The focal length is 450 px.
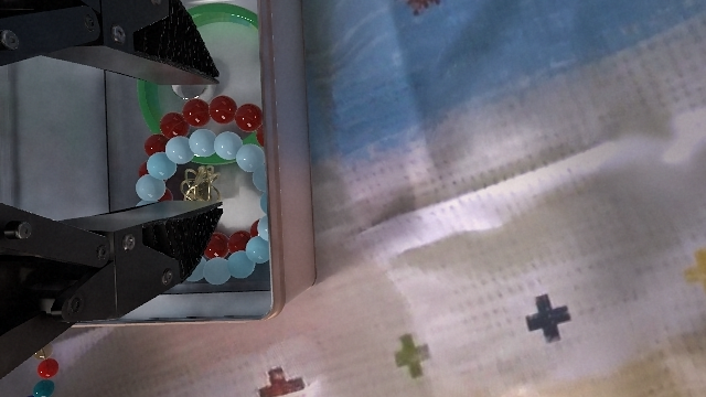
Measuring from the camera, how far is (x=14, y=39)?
0.281ft

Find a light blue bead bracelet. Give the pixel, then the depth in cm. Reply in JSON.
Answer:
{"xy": [250, 159], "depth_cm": 19.2}

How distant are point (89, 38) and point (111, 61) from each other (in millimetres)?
28

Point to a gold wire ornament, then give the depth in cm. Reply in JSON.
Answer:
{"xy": [203, 169], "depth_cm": 21.1}

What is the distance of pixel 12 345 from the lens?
0.10 m

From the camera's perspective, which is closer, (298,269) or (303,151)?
(298,269)

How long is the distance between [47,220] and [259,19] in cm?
9.3

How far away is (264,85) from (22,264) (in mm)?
86

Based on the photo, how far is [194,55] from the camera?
16.5 centimetres

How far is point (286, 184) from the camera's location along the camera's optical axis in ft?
0.56

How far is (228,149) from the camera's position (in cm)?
19.3

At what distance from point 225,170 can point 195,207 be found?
48 mm

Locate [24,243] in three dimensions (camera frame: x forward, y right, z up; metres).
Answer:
(0.092, -0.067, -0.009)

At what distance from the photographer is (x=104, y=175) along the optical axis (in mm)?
223

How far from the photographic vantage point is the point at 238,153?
19.4cm

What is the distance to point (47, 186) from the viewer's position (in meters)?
0.19

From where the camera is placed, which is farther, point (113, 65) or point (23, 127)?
point (23, 127)

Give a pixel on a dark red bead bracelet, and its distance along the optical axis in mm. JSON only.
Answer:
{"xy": [252, 120], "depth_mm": 198}

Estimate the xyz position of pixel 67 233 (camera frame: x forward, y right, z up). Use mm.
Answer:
(104, -66, -8)

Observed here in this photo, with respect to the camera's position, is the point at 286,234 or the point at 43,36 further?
the point at 286,234
